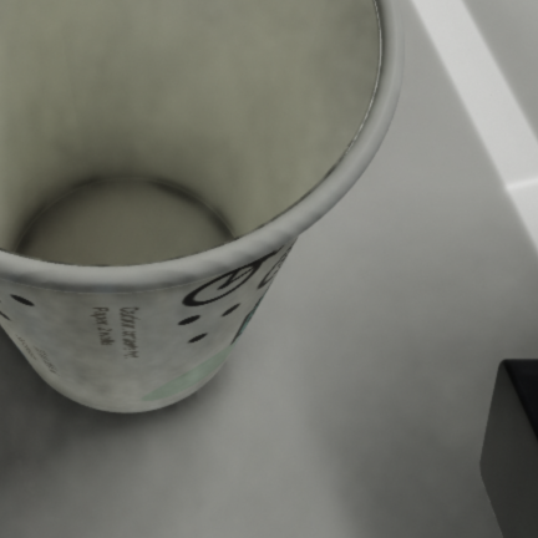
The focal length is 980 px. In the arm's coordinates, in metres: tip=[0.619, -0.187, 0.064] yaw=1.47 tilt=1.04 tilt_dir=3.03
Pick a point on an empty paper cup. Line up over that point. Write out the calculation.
Empty paper cup: pixel (82, 80)
Going straight down, the gripper lands at: (168, 483)
Gap right in the image: about -0.020 m
Gap up in the image: about 0.077 m
Image right, in the arm's axes = (cos(yaw), sin(yaw)) = (cos(1.47), sin(1.47)) = (0.101, 0.995)
Image up, in the arm's axes = (-sin(yaw), cos(yaw)) = (-0.995, 0.101)
Move = gap right * image right + gap up * image up = -0.020 * (0.101, 0.995) + 0.077 * (-0.995, 0.101) = (-0.079, -0.012) m
New position = tip + move = (0.619, -0.187) + (-0.079, -0.012) = (0.540, -0.199) m
Length of the move = sqrt((-0.079)^2 + (-0.012)^2) = 0.080 m
Lined up to begin with (within 0.02 m)? 0.080 >= 0.02, so no
